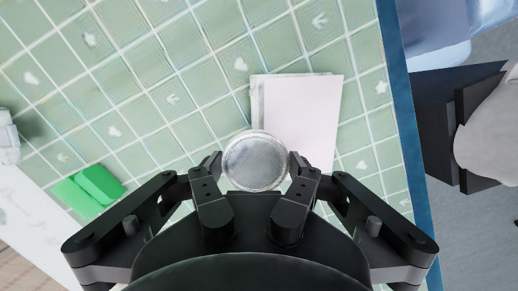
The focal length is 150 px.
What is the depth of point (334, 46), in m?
0.18
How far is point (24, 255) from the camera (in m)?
0.29
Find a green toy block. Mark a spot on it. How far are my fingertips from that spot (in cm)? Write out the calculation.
Where the fingertips would meet: pixel (255, 160), depth: about 15.4 cm
Green toy block: pixel (86, 193), depth: about 21.1 cm
Ahead = object depth - fingertip depth = 21.1 - 15.4 = 5.7 cm
Right of the fingertips: about -23.2 cm
Down from the fingertips: about 5.1 cm
Total distance = sqrt(ahead^2 + right^2 + down^2) = sqrt(5.7^2 + (-23.2)^2 + 5.1^2) = 24.4 cm
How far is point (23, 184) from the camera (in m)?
0.24
